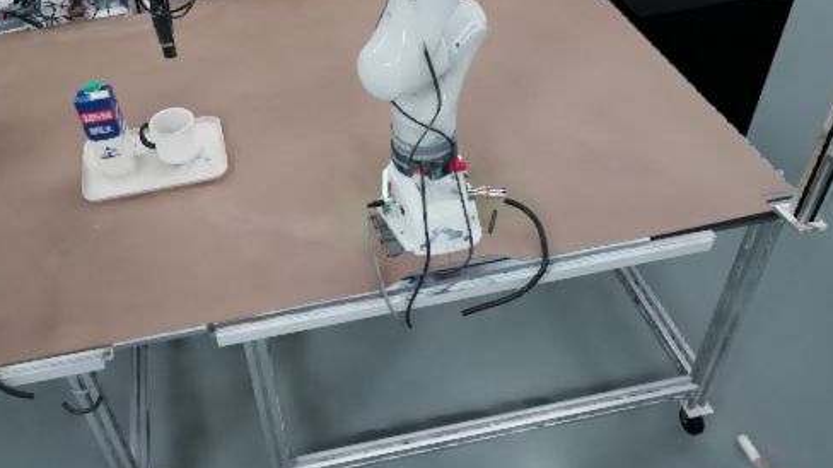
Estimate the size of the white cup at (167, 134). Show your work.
True span ≈ 12.0 cm
Opposite edges: (163, 110), (172, 163)
Span in the image = sqrt((172 - 163)^2 + (163 - 110)^2) = 54 px
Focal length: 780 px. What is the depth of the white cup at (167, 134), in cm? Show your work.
Distance from the camera = focal length * true span / span in the image = 780 * 12.0 / 54 = 173.3 cm
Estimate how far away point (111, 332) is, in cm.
136.0
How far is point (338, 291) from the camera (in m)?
1.385
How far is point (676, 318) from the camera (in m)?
2.185
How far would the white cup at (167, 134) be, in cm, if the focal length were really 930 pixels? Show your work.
Distance from the camera = focal length * true span / span in the image = 930 * 12.0 / 54 = 206.7 cm
